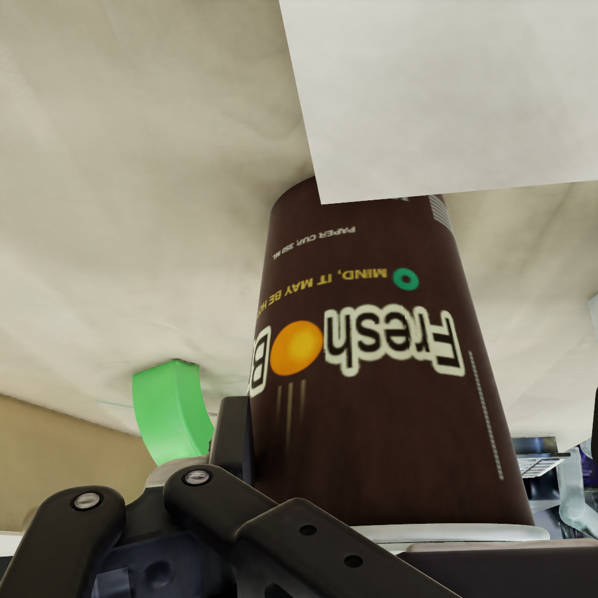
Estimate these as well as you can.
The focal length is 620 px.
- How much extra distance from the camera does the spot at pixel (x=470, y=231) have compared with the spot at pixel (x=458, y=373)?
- 6.8 centimetres
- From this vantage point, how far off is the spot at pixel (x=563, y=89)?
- 11.1 centimetres
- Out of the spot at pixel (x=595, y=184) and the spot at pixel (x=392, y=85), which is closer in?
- The spot at pixel (x=392, y=85)
